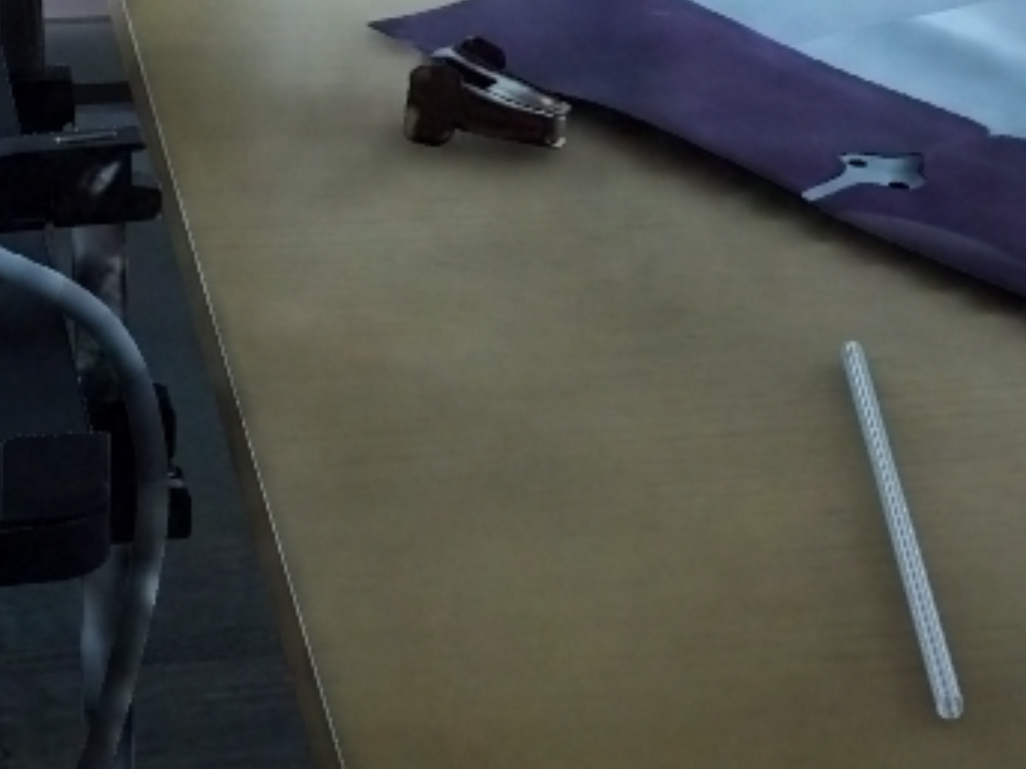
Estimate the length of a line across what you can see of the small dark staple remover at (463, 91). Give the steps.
Real size ~ 5.2 cm
Edges: (407, 90), (552, 93)
Apparent size = sqrt((552 - 407)**2 + (93 - 90)**2) = 145 px
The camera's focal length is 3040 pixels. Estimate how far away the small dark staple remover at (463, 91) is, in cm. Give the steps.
Depth = focal length * real size / apparent size = 3040 * 5.2 / 145 = 109.0 cm
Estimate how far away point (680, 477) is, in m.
0.839
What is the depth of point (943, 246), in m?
0.976
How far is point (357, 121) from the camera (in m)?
1.083
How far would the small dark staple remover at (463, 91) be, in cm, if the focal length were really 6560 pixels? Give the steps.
Depth = focal length * real size / apparent size = 6560 * 5.2 / 145 = 235.3 cm
